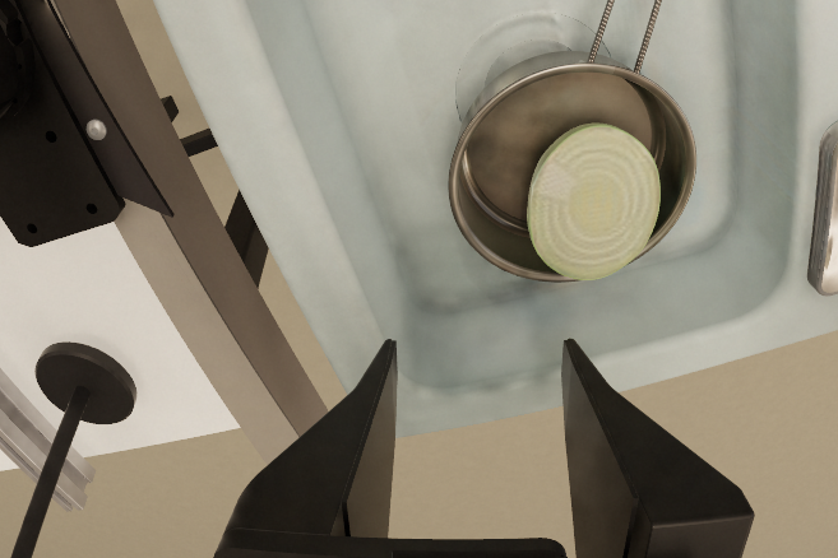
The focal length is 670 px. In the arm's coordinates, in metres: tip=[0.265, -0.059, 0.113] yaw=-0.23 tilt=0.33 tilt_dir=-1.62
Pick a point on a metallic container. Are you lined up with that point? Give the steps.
Metallic container: pixel (475, 182)
Where the gripper would land: (458, 185)
Offset right in the picture ≈ 0.009 m
Offset up in the picture ≈ -0.015 m
Picture right, in the arm's axes = (cos(yaw), sin(yaw)) = (cos(-0.23), sin(-0.23)) = (0.974, -0.228)
Picture up, in the arm's axes = (-sin(yaw), cos(yaw)) = (0.228, 0.974)
Move = offset right × picture right + offset up × picture up = 0.009 × (0.974, -0.228) + (-0.015) × (0.228, 0.974) = (0.005, -0.017) m
Target = tip + move = (0.265, -0.059) + (0.005, -0.017) = (0.270, -0.076) m
Length of the move = √(0.005² + (-0.017)²) = 0.018 m
Lined up (within 0.02 m)? 0.018 < 0.02, so yes
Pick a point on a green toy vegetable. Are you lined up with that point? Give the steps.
Green toy vegetable: pixel (596, 184)
Where the gripper would land: (458, 185)
Offset right in the picture ≈ 0.053 m
Offset up in the picture ≈ 0.001 m
Picture right, in the arm's axes = (cos(yaw), sin(yaw)) = (cos(-0.23), sin(-0.23)) = (0.974, -0.228)
Picture up, in the arm's axes = (-sin(yaw), cos(yaw)) = (0.228, 0.974)
Move = offset right × picture right + offset up × picture up = 0.053 × (0.974, -0.228) + 0.001 × (0.228, 0.974) = (0.052, -0.011) m
Target = tip + move = (0.265, -0.059) + (0.052, -0.011) = (0.317, -0.070) m
Length of the move = √(0.052² + (-0.011)²) = 0.053 m
Lined up (within 0.02 m)? 0.053 ≥ 0.02, so no
